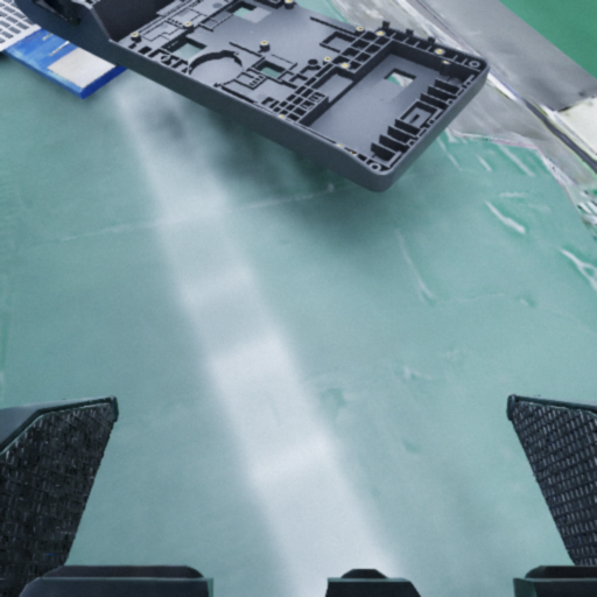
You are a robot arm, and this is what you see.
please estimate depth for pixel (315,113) Somewhere near 179 mm.
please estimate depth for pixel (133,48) Somewhere near 206 mm.
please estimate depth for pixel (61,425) Somewhere near 81 mm.
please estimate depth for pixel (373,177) Somewhere near 157 mm.
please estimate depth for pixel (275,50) Somewhere near 203 mm.
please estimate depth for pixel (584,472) Somewhere near 77 mm.
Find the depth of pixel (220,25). I'd say 215 mm.
